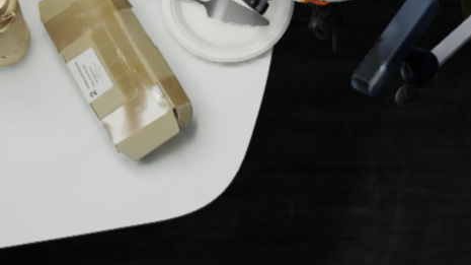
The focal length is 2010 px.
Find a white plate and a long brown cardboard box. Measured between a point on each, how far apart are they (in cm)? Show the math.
White plate: at (202, 30), depth ≈ 339.3 cm
Long brown cardboard box: at (109, 44), depth ≈ 329.7 cm
Difference across the image ≈ 14.4 cm
Depth difference = 339.3 - 329.7 = 9.6 cm
Total distance = √(difference across the image² + depth difference²) = √(14.4² + 9.6²) = 17.3 cm
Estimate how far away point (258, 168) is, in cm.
411.8
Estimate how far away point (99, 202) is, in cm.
328.6
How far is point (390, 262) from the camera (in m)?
4.070
